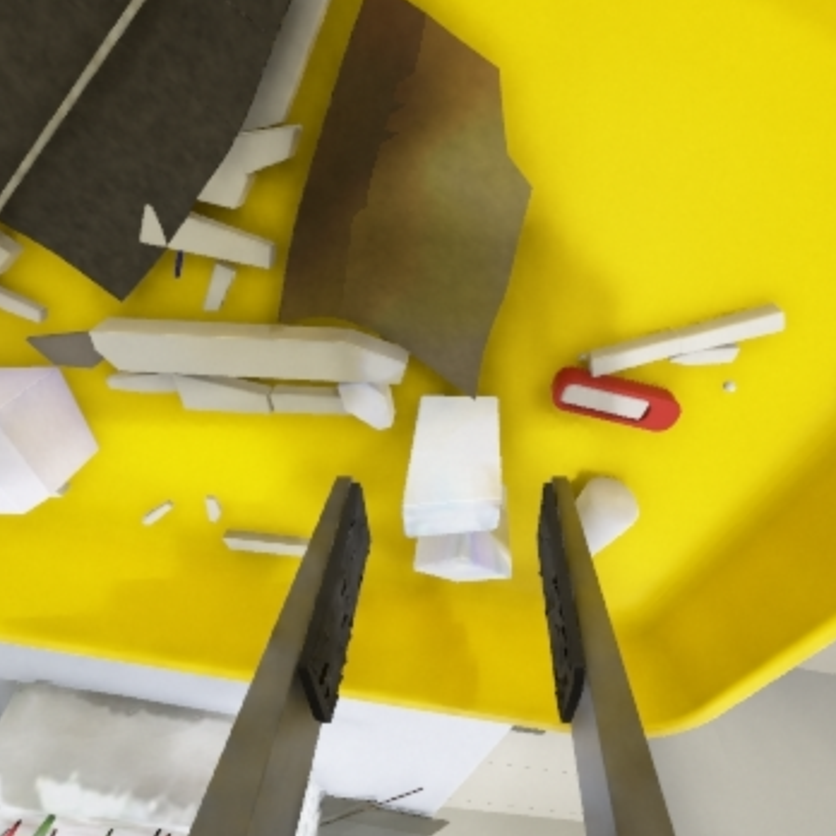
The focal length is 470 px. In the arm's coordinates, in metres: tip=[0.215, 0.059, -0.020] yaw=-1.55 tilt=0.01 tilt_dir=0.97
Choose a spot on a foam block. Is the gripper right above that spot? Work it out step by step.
Foam block: pixel (1, 462)
Going straight down, the gripper lands at: (457, 433)
Gap right in the picture ≈ -0.121 m
Gap up in the picture ≈ 0.012 m, ignoring height (the point only appears below the landing spot because of the viewpoint)
Picture right, in the arm's axes = (cos(yaw), sin(yaw)) = (cos(-1.55), sin(-1.55)) = (0.021, -1.000)
Picture up, in the arm's axes = (-sin(yaw), cos(yaw)) = (1.000, 0.021)
Move = gap right · picture right + gap up · picture up = -0.121 · (0.021, -1.000) + 0.012 · (1.000, 0.021) = (0.009, 0.121) m
New position = tip + move = (0.215, 0.059) + (0.009, 0.121) = (0.224, 0.180) m
Distance to move = √(0.009² + 0.121²) = 0.121 m
Lined up (within 0.02 m)? 0.121 ≥ 0.02, so no
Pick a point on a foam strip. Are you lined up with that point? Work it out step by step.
Foam strip: pixel (623, 356)
Going straight down, the gripper lands at: (457, 433)
Gap right in the picture ≈ 0.046 m
Gap up in the picture ≈ 0.033 m
Picture right, in the arm's axes = (cos(yaw), sin(yaw)) = (cos(-1.55), sin(-1.55)) = (0.021, -1.000)
Picture up, in the arm's axes = (-sin(yaw), cos(yaw)) = (1.000, 0.021)
Move = gap right · picture right + gap up · picture up = 0.046 · (0.021, -1.000) + 0.033 · (1.000, 0.021) = (0.034, -0.045) m
New position = tip + move = (0.215, 0.059) + (0.034, -0.045) = (0.249, 0.014) m
Distance to move = √(0.034² + (-0.045)²) = 0.056 m
Lined up (within 0.02 m)? 0.056 ≥ 0.02, so no
